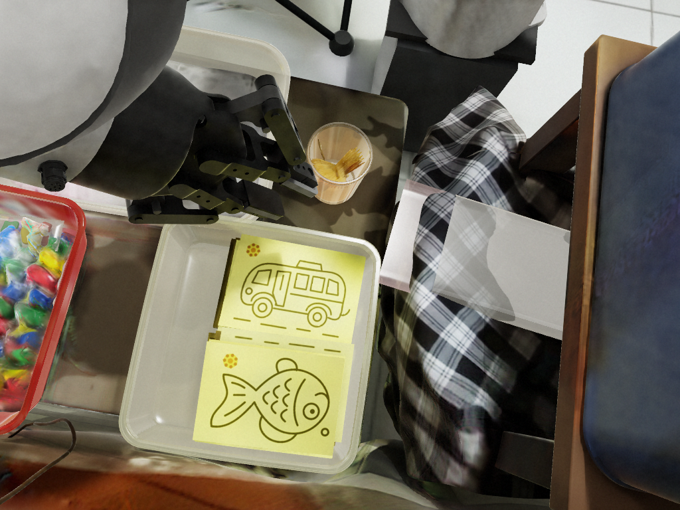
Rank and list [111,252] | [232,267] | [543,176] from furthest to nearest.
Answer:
[111,252], [232,267], [543,176]

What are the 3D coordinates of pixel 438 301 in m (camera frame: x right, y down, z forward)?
(0.076, 0.036, 0.435)

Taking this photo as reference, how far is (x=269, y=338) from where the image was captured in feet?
1.607

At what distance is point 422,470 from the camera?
45.9 cm

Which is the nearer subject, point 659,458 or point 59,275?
point 659,458

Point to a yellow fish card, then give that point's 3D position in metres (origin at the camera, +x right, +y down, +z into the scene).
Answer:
(267,390), at (-0.062, 0.115, 0.480)

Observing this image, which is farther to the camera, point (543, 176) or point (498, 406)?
point (543, 176)

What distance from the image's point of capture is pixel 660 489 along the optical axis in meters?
0.253

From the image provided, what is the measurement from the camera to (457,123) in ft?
1.721

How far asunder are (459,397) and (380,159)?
0.915ft

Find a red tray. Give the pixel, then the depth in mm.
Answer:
(12, 196), 495 mm

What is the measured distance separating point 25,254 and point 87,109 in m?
0.453

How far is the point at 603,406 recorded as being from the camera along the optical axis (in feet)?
0.931

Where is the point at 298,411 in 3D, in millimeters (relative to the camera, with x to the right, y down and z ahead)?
(-35, 134, 480)

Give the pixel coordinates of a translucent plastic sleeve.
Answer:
[475,268]

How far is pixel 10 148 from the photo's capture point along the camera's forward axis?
0.122 meters

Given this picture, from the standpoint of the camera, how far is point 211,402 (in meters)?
0.476

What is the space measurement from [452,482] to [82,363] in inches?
13.49

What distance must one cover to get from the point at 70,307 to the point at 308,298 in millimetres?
226

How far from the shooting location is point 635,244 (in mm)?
289
